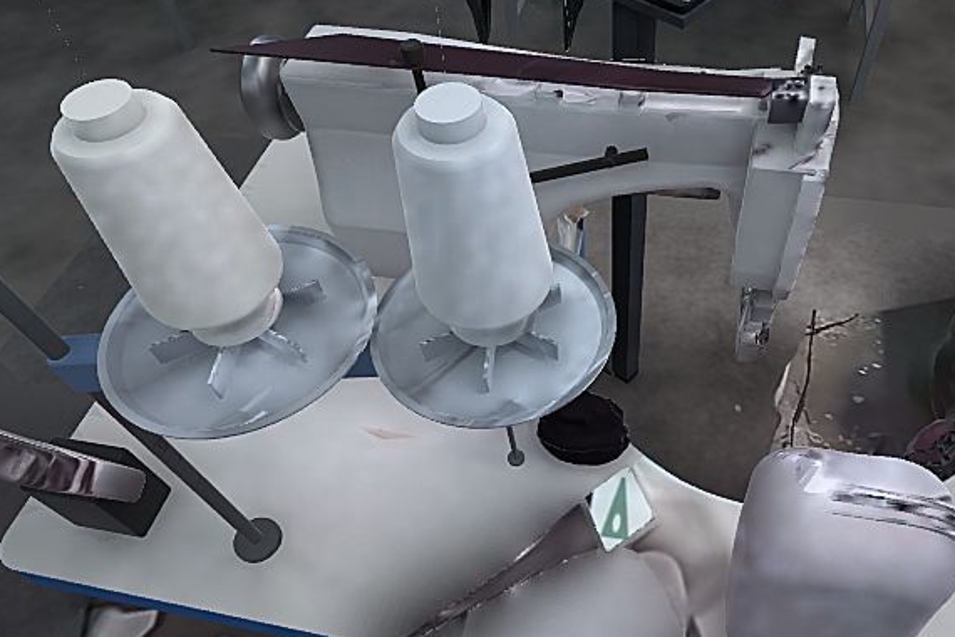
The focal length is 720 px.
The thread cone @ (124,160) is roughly 0.059 m across.
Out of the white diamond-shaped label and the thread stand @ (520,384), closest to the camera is the thread stand.
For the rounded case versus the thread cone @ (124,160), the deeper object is the rounded case.
